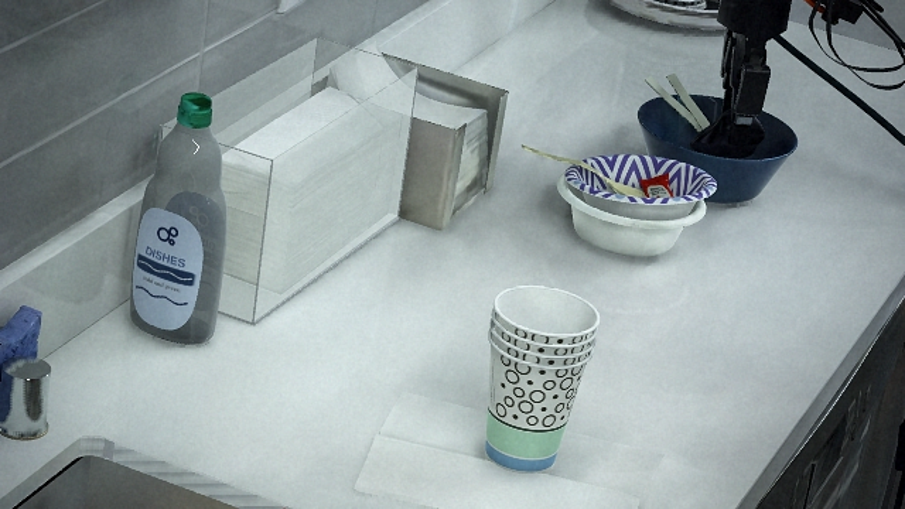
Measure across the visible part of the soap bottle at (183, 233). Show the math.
Real size ≈ 8.2 cm
Opposite edges: (137, 227), (227, 239)
Size in pixels = sqrt((227 - 137)^2 + (239 - 227)^2) = 91 px
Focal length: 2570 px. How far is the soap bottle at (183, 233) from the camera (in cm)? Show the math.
Depth = focal length * real size / size in pixels = 2570 * 8.2 / 91 = 231.6 cm
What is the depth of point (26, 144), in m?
2.111
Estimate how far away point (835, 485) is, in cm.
263.5
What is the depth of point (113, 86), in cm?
222.7
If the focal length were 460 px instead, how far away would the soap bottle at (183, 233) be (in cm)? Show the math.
Depth = focal length * real size / size in pixels = 460 * 8.2 / 91 = 41.5 cm
